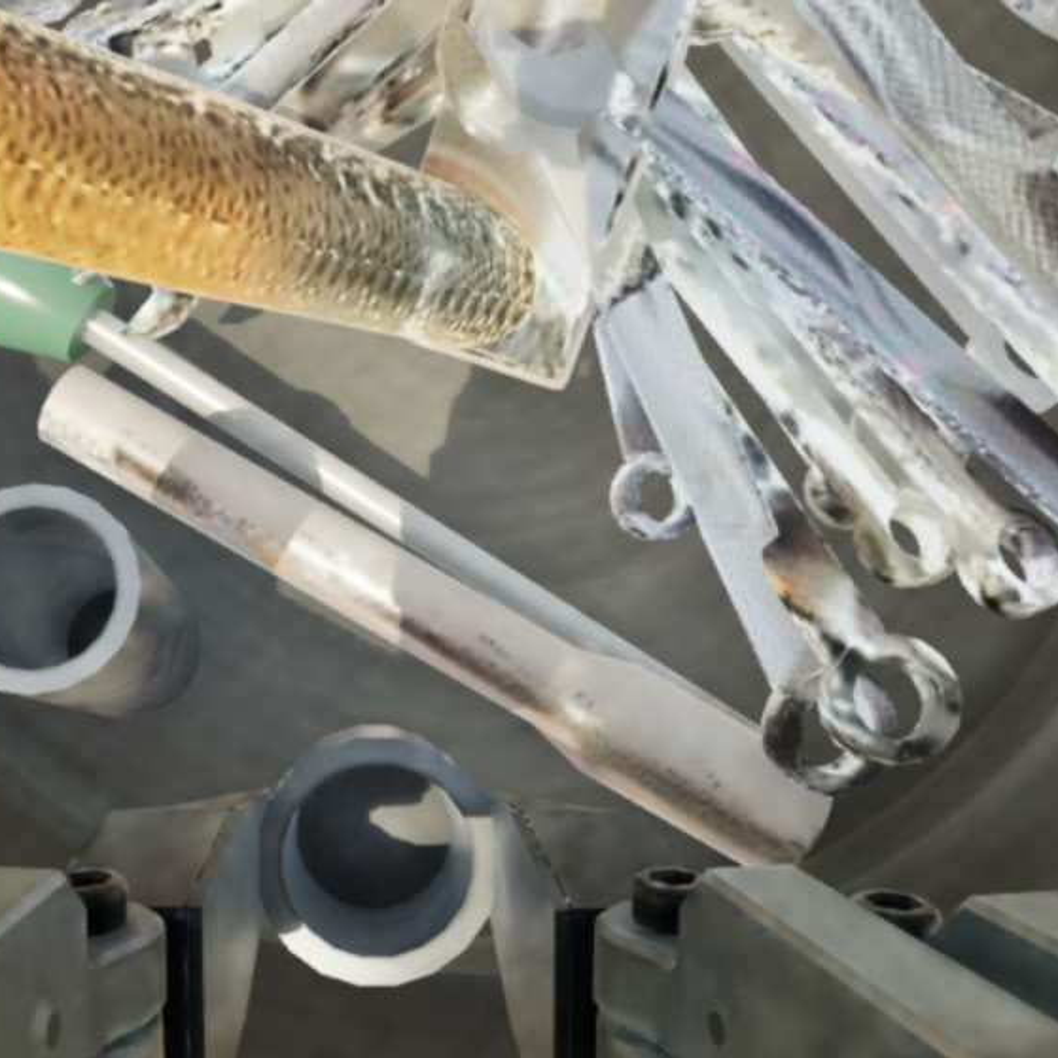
The true width of the short grey hollow cylinder at (345, 864) is 0.025 m.
Measured point to point, the grey hollow cylinder at (4, 614) and the rust-stained metal bar at (619, 744) are 0.107 m apart.
Of the two, the rust-stained metal bar at (619, 744) and the grey hollow cylinder at (4, 614), the one nearest the camera is the grey hollow cylinder.
From the camera's viewpoint, the closer of the spanner at (617, 281) and the short grey hollow cylinder at (345, 864) is the short grey hollow cylinder.
The distance of the spanner at (617, 281) from the short grey hollow cylinder at (345, 864) is about 0.106 m.
